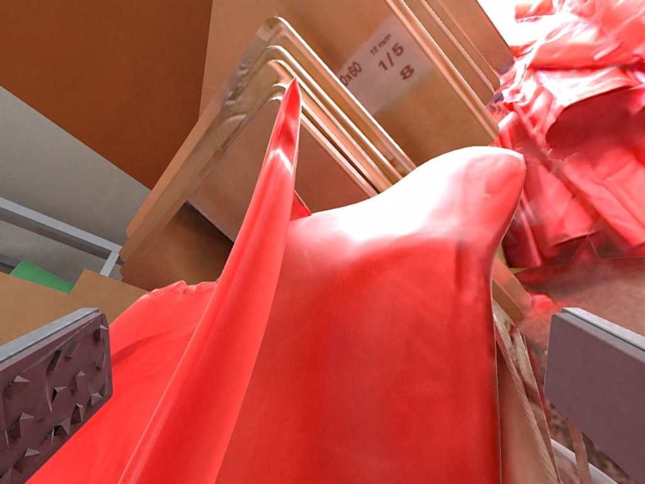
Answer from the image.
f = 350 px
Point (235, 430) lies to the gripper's left.
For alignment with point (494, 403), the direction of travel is right.
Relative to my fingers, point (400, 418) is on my right.
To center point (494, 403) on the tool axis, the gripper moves 60 mm right and 41 mm down.
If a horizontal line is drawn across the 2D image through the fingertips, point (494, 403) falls below it.
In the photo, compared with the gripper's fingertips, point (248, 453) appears lower.
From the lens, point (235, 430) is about 173 mm away.
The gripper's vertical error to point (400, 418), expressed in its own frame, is 45 mm down.
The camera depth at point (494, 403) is 126 mm.
